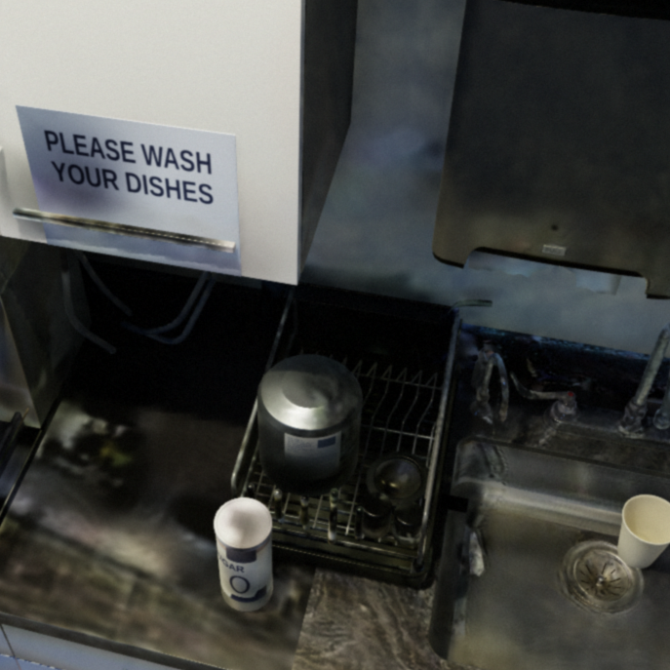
Where along the depth axis is the sink strainer seen at 611,581, counting from the camera, in m? No need to be exact. Answer in a sentence.
=> The camera depth at the sink strainer seen at 611,581 is 1.6 meters.
Tell me the distance from the camera to the sugar canister seen at 252,571. Use m. No need to be exact. Answer in a sentence.
=> Measured from the camera, the sugar canister seen at 252,571 is 1.4 meters away.
Is the breadth of the sugar canister seen at 252,571 smaller than 0.04 meters?
=> no
